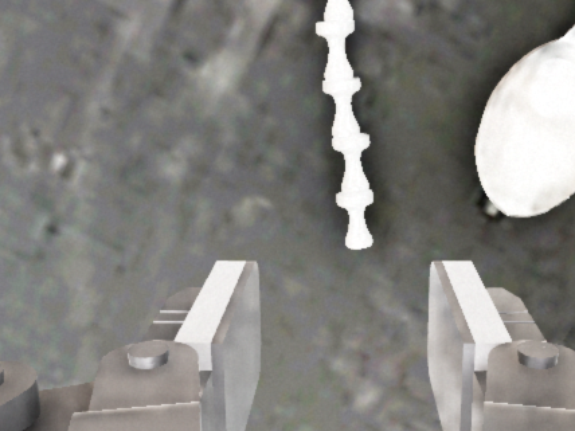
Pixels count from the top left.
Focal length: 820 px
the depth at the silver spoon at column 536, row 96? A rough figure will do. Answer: It's about 22 cm away.
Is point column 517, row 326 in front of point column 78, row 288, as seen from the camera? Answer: yep
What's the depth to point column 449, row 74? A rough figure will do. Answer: Somewhere near 22 cm.
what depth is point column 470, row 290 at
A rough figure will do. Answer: Somewhere near 13 cm.
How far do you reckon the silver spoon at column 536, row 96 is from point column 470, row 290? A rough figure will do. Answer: ~11 cm
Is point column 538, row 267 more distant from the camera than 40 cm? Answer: nope
